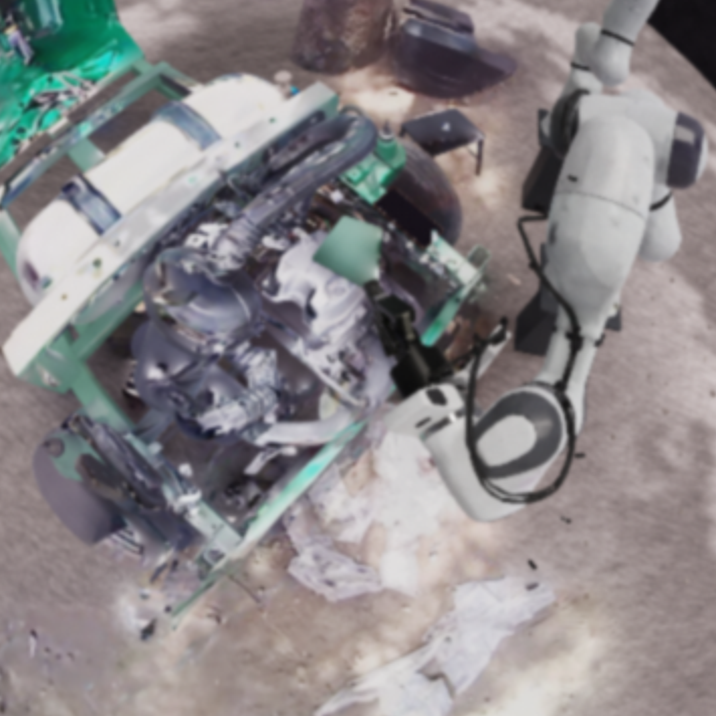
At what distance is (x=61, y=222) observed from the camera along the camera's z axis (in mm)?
710

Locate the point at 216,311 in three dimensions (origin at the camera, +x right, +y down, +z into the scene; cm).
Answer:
(-19.9, -6.3, 60.6)

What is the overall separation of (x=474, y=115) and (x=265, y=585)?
196.8 centimetres

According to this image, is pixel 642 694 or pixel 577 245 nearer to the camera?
pixel 577 245

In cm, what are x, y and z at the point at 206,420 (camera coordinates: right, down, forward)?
(-21.3, 8.9, 60.4)

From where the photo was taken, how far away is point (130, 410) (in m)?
1.244

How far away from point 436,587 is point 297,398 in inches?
27.14

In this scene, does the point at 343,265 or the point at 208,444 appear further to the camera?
the point at 208,444

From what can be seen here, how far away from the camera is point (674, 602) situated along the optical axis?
3.549 ft

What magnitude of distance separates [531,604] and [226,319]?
3.739 feet

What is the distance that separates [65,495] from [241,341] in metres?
0.552

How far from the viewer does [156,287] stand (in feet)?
1.909

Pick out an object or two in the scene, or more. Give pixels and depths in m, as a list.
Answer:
- white plastic wrap scraps (410, 688): 1.002 m
- stool (458, 138): 1.397 m

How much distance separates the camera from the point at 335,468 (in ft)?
3.955

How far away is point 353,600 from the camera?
1102mm

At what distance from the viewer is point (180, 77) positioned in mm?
1154

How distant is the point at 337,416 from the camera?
29.19 inches

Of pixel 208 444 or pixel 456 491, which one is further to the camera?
pixel 208 444
